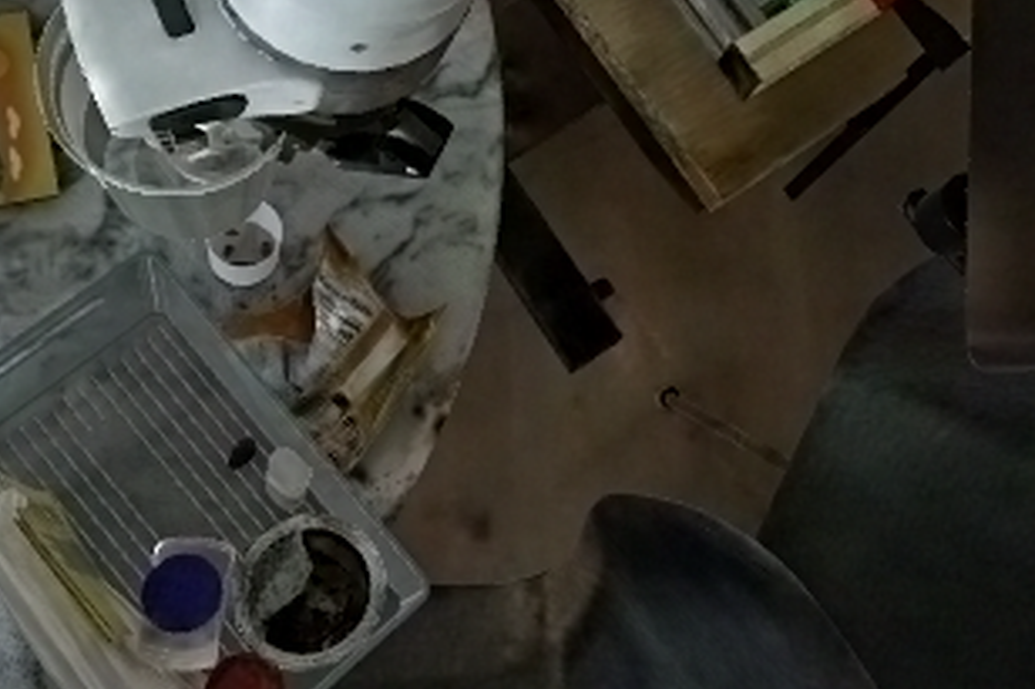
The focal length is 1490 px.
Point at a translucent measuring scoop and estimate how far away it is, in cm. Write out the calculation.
Position in the image: (267, 216)
Endpoints: (215, 272), (281, 229)
Size in the image = √((281 - 215)² + (272 - 229)²) = 79 px
Actual size ≈ 5.1 cm
Depth = focal length × actual size / size in the image = 1490 × 5.1 / 79 = 96.2 cm
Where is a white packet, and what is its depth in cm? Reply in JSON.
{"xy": [65, 643], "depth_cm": 68.1}
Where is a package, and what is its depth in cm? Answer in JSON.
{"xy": [48, 515], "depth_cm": 83.9}
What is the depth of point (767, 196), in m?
1.927
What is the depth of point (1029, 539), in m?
1.375
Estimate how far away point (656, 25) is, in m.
1.152
